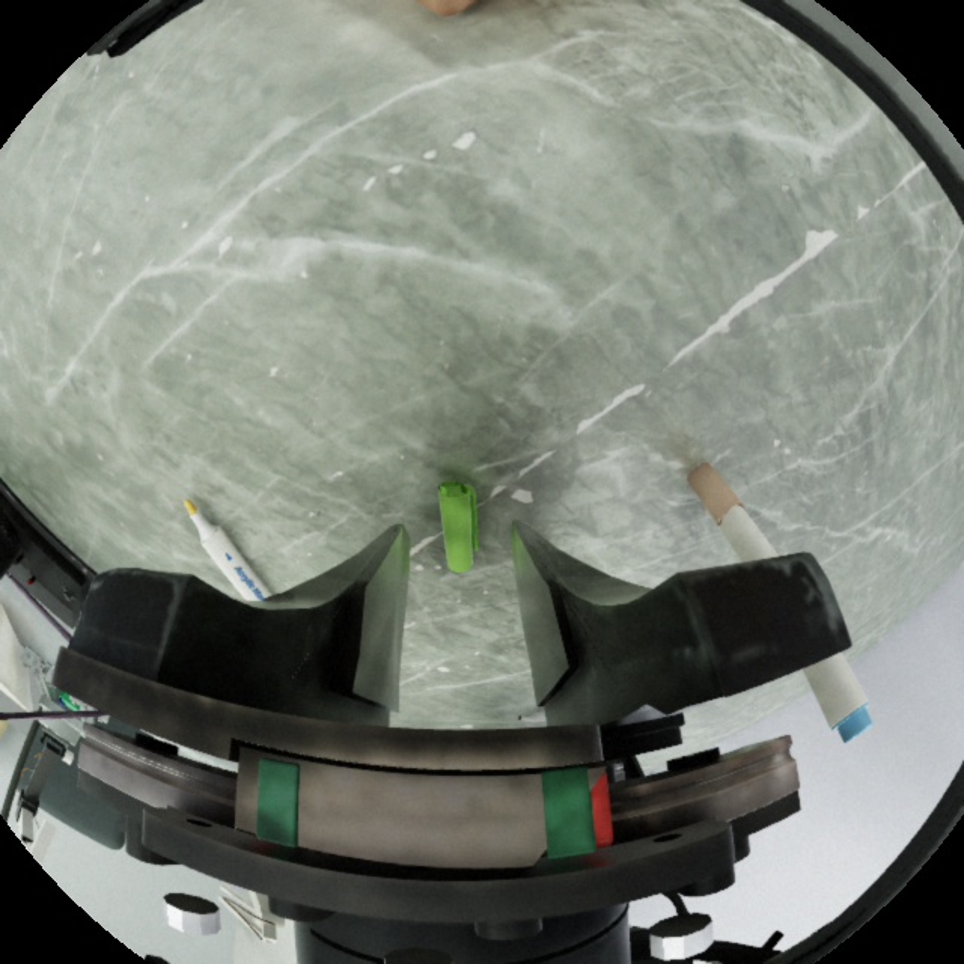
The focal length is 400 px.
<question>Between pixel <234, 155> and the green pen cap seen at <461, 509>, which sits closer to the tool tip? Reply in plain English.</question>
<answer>It's the green pen cap seen at <461, 509> that's closer.</answer>
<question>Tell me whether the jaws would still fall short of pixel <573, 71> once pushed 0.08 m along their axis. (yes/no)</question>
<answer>no</answer>
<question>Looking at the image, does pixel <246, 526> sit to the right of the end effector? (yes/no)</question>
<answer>no</answer>
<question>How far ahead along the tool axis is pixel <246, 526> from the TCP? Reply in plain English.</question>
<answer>About 0.014 m, forward only.</answer>
